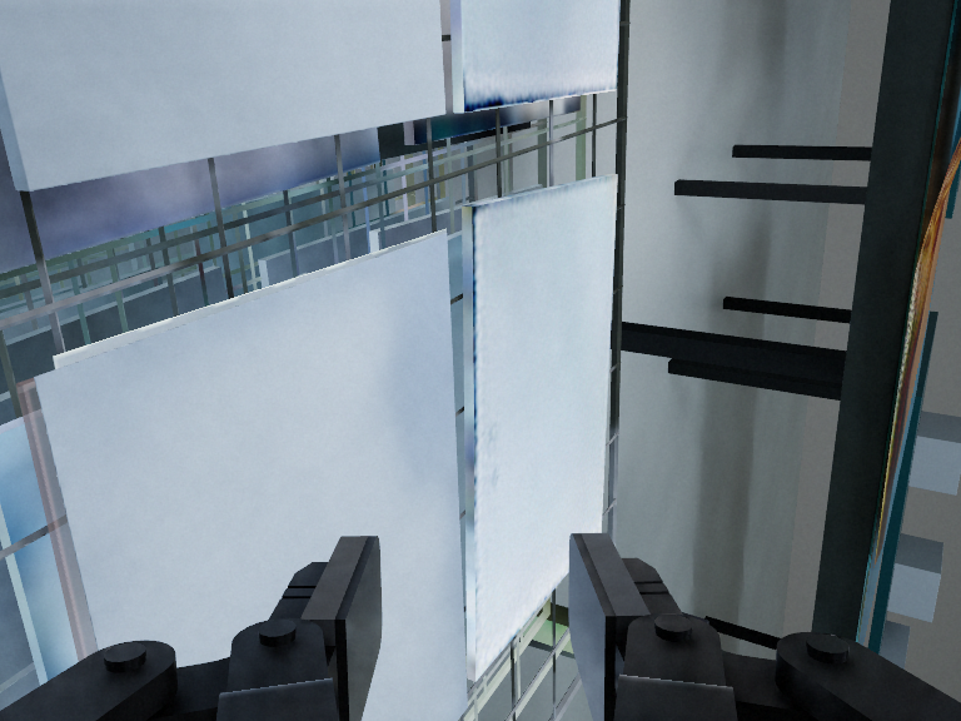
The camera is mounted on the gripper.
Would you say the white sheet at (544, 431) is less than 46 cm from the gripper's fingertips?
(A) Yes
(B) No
(A) Yes
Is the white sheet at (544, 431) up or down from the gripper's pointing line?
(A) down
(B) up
(A) down
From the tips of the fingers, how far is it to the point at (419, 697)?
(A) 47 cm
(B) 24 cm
(B) 24 cm
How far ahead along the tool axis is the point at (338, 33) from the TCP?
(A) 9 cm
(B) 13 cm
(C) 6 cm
(B) 13 cm
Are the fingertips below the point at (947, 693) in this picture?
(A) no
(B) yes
(A) no
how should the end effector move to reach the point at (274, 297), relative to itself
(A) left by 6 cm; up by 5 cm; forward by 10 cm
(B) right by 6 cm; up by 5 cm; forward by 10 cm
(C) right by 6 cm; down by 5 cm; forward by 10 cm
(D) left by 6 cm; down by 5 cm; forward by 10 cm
(A) left by 6 cm; up by 5 cm; forward by 10 cm
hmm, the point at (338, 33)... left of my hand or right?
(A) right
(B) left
(B) left
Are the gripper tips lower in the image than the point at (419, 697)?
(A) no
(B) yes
(A) no
